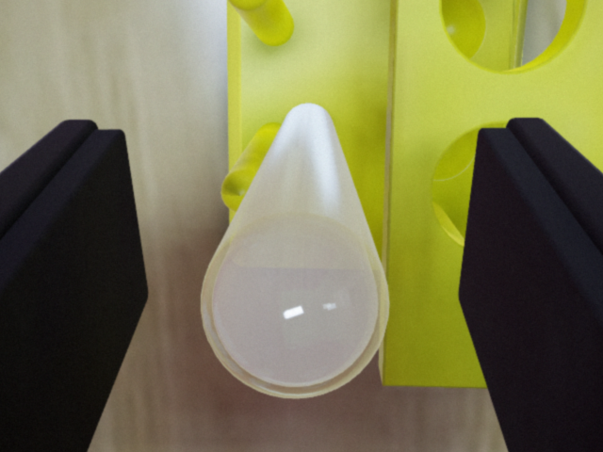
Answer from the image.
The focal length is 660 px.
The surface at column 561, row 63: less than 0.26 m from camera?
yep
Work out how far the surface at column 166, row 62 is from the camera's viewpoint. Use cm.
About 19.5 cm.
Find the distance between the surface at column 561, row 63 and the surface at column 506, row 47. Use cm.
7.7 cm
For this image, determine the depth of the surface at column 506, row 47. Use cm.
It's 18.1 cm away.
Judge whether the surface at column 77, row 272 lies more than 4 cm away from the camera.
yep
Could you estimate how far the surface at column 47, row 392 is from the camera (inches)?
The surface at column 47, row 392 sits about 2.0 in away.
